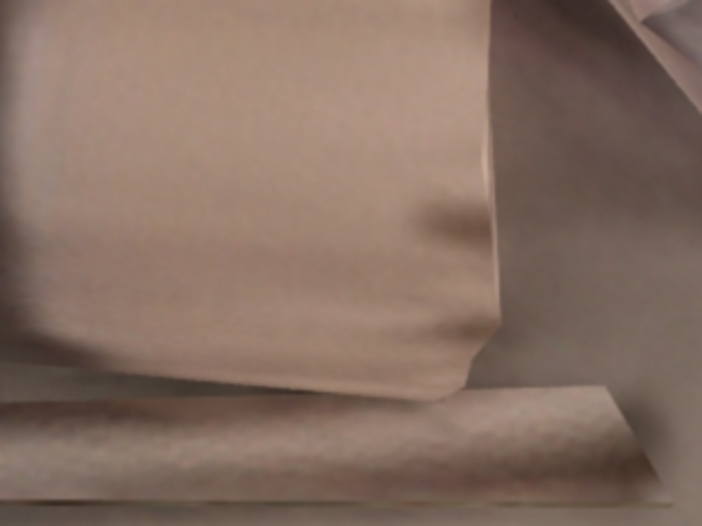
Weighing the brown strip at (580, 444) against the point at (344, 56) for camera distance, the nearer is the point at (344, 56).
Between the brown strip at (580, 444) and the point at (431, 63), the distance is 10.9cm.
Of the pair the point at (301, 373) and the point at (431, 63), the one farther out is the point at (301, 373).
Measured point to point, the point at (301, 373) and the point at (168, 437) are 3.7cm apart.
